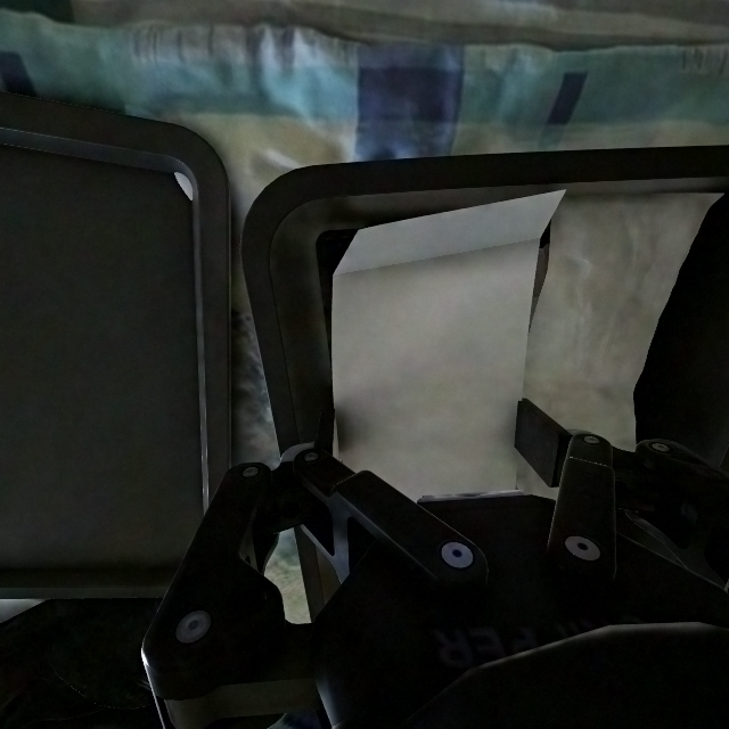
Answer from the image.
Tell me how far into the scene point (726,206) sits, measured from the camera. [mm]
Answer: ~172mm
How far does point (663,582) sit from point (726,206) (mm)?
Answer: ~197mm
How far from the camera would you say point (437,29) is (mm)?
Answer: ~188mm
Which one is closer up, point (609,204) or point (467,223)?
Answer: Point (467,223)
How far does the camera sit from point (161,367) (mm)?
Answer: ~248mm
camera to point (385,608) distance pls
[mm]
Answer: ~67mm
